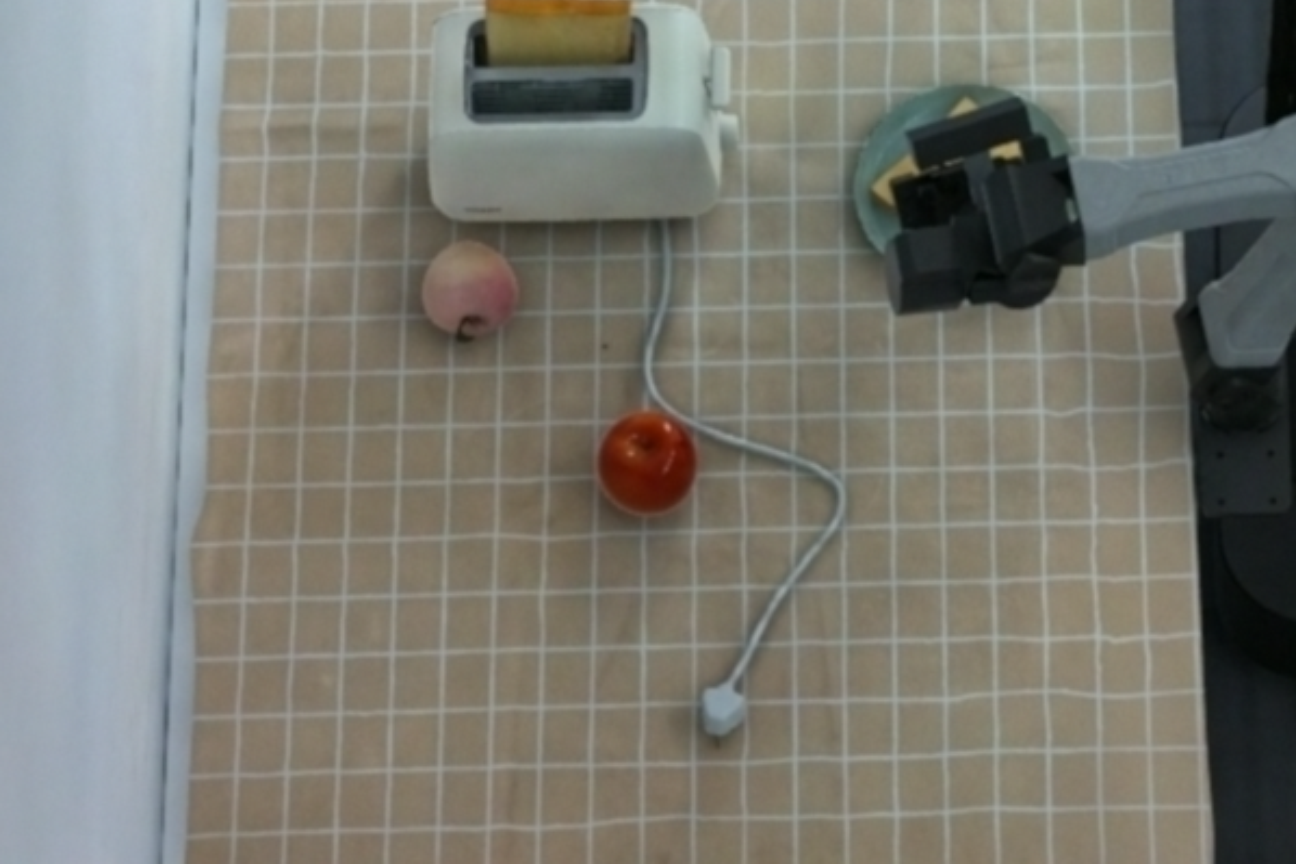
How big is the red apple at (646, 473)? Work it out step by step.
True span ≈ 8.1 cm
Endpoints: (646, 411), (646, 515)
Span in the image = 515 - 411 = 104 px
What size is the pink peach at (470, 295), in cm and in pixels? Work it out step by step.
True span ≈ 7.5 cm
Endpoints: (446, 249), (490, 331)
Span in the image = √((490 - 446)² + (331 - 249)²) = 93 px
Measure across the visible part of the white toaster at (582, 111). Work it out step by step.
True span ≈ 23.2 cm
Endpoints: (429, 115), (725, 108)
Span in the image = √((725 - 429)² + (115 - 108)²) = 296 px
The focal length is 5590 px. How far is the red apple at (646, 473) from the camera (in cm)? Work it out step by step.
Distance = focal length × true span / span in the image = 5590 × 8.1 / 104 = 435.4 cm
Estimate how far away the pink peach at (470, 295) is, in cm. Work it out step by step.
Distance = focal length × true span / span in the image = 5590 × 7.5 / 93 = 450.8 cm
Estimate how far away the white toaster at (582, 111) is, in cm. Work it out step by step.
Distance = focal length × true span / span in the image = 5590 × 23.2 / 296 = 438.1 cm
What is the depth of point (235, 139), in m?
4.549
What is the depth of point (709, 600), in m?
4.369
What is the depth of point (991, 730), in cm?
431.9
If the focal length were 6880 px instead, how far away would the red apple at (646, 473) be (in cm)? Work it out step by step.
Distance = focal length × true span / span in the image = 6880 × 8.1 / 104 = 535.8 cm
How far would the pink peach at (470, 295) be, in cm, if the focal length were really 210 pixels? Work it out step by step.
Distance = focal length × true span / span in the image = 210 × 7.5 / 93 = 16.9 cm
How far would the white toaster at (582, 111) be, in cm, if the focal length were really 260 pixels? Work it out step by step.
Distance = focal length × true span / span in the image = 260 × 23.2 / 296 = 20.4 cm
